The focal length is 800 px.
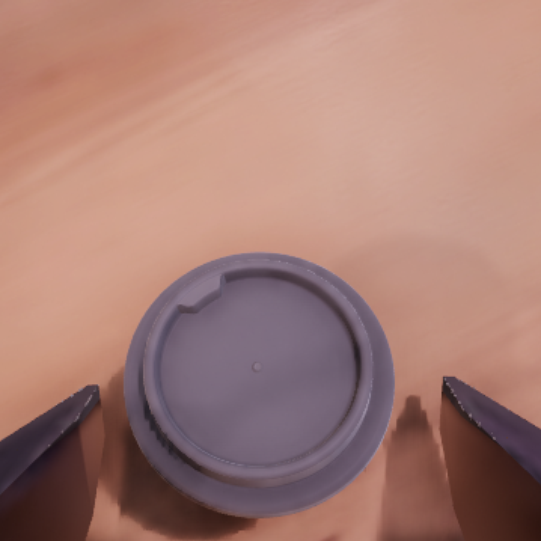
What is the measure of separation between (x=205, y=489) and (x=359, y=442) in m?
0.02

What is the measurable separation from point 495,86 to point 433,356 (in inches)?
2.47

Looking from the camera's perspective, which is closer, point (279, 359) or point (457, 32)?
point (279, 359)

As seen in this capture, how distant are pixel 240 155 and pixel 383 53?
0.132 feet

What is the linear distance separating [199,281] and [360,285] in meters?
0.05

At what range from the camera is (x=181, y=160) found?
166 millimetres

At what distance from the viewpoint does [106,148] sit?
0.549 ft

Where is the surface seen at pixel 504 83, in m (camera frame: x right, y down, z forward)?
(0.050, -0.040, 0.173)

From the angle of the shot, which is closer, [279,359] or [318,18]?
[279,359]

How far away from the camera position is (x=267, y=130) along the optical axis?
16.9 cm

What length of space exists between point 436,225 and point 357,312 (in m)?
0.06

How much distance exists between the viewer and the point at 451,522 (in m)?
0.14

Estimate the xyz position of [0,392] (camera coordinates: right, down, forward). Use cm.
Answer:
(-5.0, 2.2, 14.5)

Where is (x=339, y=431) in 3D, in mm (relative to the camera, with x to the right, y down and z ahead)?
(8, 20, 98)

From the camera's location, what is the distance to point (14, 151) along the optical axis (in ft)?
0.55

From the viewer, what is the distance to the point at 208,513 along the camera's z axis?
0.446ft

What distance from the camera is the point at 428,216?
159mm

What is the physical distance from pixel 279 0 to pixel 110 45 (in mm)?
40

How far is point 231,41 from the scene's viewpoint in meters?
0.18

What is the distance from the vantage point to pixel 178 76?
0.17 m
